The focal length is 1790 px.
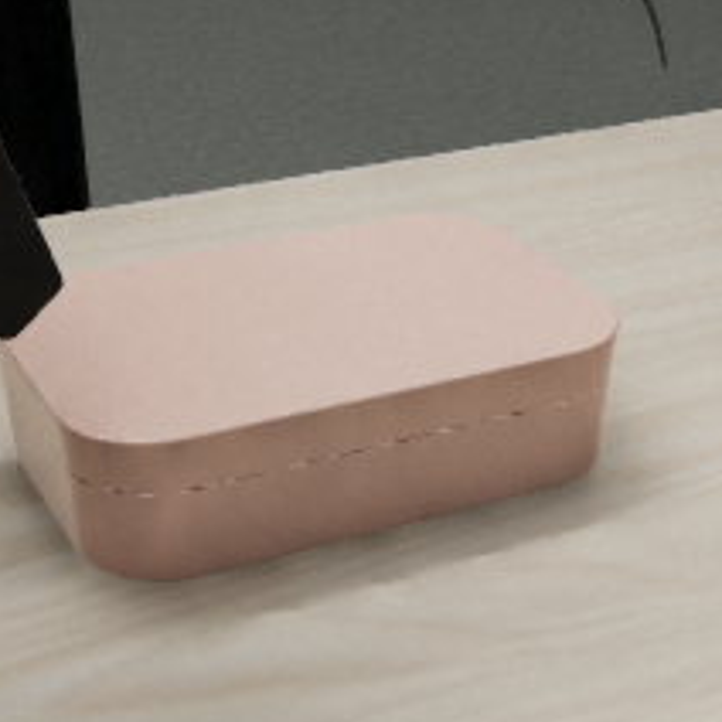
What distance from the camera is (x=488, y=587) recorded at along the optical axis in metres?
0.354

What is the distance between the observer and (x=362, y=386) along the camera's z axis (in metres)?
0.360

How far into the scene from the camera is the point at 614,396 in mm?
430

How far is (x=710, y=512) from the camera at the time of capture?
1.243 feet

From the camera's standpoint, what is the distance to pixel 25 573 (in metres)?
0.364

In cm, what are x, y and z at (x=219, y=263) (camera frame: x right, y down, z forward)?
(-3.2, -2.2, 41.9)

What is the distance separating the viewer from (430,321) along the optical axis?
38.8cm

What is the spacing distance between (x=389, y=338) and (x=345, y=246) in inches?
2.06

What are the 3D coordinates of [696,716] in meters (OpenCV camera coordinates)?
(0.060, 0.064, 0.314)

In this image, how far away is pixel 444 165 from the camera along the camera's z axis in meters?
0.579

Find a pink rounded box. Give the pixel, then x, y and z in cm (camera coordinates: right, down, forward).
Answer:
(240, 430), at (-2.3, 1.4, 34.7)

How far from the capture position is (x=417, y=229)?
0.436 m
